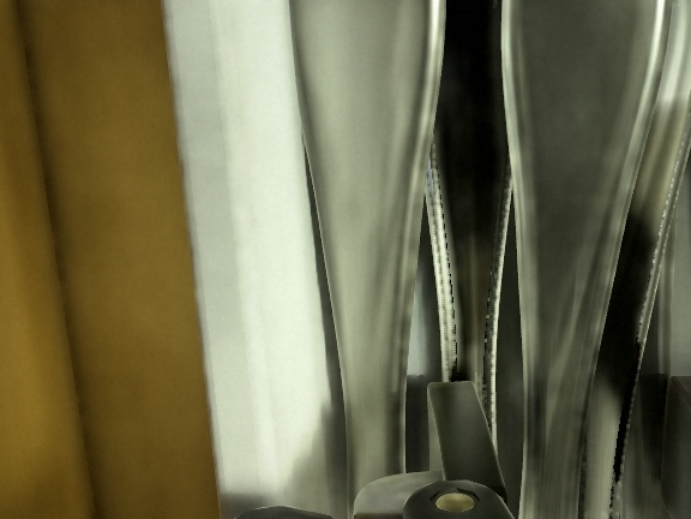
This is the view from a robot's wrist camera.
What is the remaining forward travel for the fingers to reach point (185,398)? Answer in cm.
0.9 cm
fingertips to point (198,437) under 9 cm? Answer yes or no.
Yes
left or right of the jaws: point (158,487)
Left
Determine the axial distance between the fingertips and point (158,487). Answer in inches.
0.3 in
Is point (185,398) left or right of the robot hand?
Left
